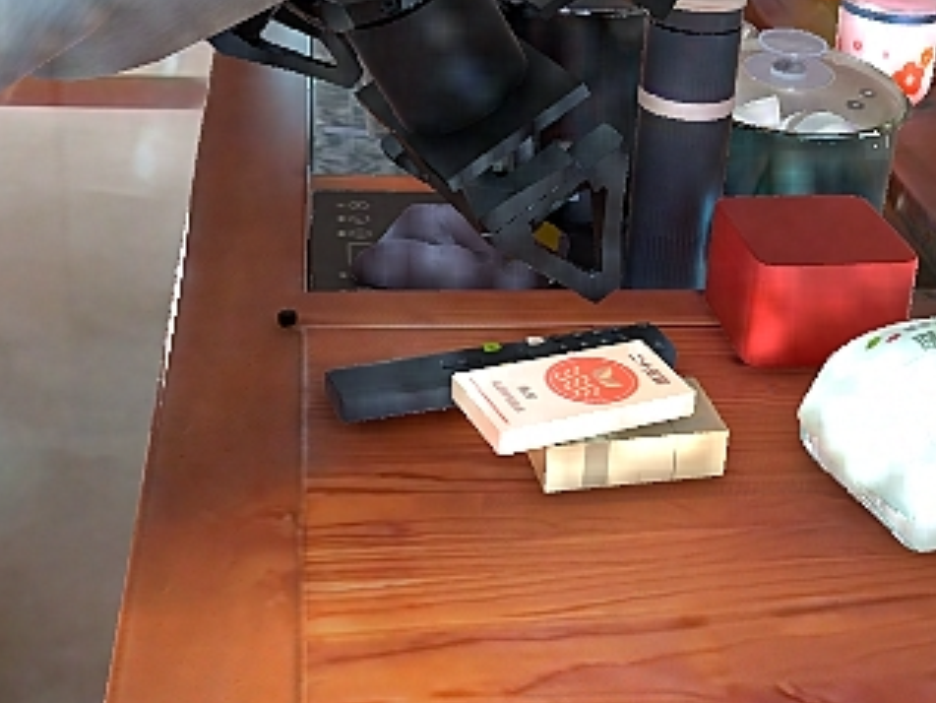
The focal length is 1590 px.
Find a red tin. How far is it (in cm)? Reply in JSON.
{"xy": [822, 302], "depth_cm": 84.1}
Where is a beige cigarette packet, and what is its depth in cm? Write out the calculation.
Location: (668, 444)
Opposite edges: (563, 490), (719, 419)
Size in the image = √((719 - 563)² + (490 - 419)²) = 171 px
Actual size ≈ 8.1 cm
Depth = focal length · actual size / size in the image = 1590 · 8.1 / 171 = 75.3 cm
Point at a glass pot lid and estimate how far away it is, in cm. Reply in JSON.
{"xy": [804, 87], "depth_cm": 101.5}
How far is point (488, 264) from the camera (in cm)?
95.0
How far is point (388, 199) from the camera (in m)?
1.074
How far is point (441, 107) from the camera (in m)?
0.614
